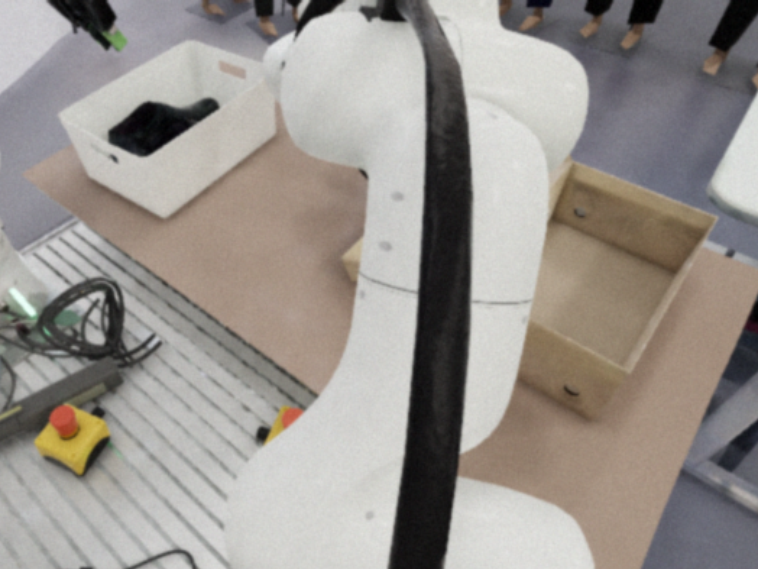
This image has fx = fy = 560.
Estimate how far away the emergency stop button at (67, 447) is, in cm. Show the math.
True size ≈ 8.7 cm
Edges: (56, 466), (88, 414)
Size in the image = sqrt((88 - 56)^2 + (466 - 414)^2) = 61 px
Distance = focal length * true size / size in the image = 560 * 8.7 / 61 = 79.9 cm
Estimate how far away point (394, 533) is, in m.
0.18
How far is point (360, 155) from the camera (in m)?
0.37
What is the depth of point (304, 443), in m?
0.37
